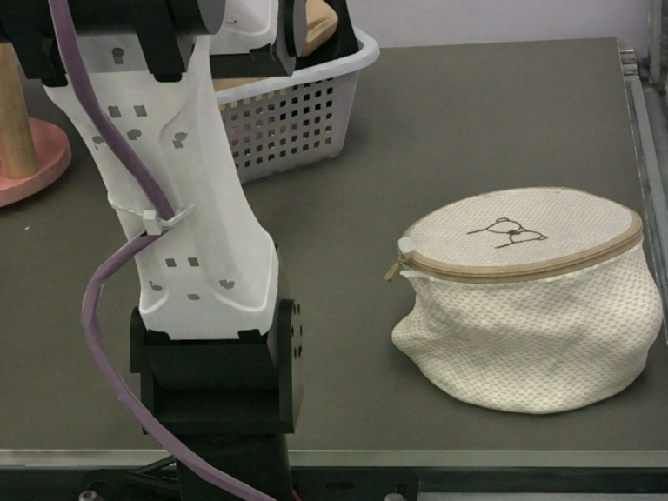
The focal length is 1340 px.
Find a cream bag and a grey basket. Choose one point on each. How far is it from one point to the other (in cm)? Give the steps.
Cream bag: pixel (478, 269), depth: about 82.0 cm
Grey basket: pixel (350, 67), depth: about 113.7 cm
Difference across the image: about 18.3 cm
Depth difference = 113.7 - 82.0 = 31.7 cm
Total distance = sqrt(difference across the image^2 + depth difference^2) = sqrt(18.3^2 + 31.7^2) = 36.6 cm
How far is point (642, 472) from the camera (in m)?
0.811
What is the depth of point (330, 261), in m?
1.048
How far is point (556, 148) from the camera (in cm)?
118.7
